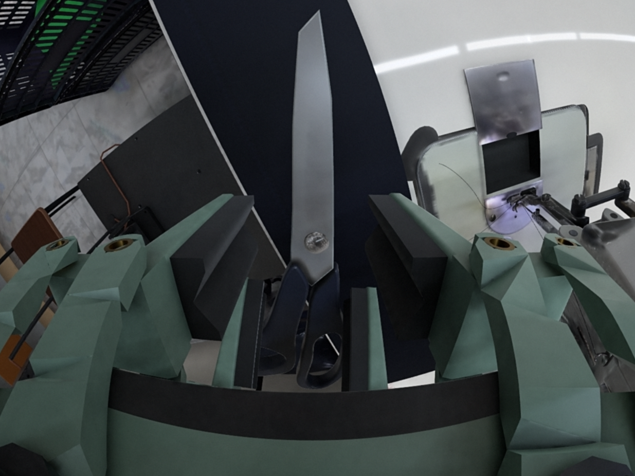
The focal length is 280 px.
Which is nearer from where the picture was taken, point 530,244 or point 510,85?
point 510,85

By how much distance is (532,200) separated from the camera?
6.62 inches

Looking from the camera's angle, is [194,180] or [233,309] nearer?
[233,309]

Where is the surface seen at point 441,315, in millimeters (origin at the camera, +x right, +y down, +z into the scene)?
(26, 16, 53)

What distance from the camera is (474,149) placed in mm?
173

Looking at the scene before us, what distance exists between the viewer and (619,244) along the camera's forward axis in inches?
3.08

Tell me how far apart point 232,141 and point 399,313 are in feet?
0.506

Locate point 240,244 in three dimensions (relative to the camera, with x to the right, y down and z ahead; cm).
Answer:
(-2.5, 0.2, 8.9)

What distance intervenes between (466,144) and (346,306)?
0.452 ft

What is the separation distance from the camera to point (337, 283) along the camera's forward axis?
0.133m

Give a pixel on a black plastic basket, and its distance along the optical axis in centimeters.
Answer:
[65, 47], 36.3 centimeters

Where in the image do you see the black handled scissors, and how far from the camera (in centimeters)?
(316, 104), 9.1 centimeters

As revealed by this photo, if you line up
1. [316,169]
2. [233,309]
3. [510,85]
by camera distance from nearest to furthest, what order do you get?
[233,309] → [316,169] → [510,85]

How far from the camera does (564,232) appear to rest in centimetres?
12.0

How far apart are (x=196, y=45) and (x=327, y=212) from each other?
13.5 centimetres

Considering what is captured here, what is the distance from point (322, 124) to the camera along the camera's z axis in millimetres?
95

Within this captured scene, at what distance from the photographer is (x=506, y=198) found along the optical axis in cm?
19.3

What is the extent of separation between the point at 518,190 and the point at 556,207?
0.162 ft

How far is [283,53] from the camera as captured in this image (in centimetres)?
14.1
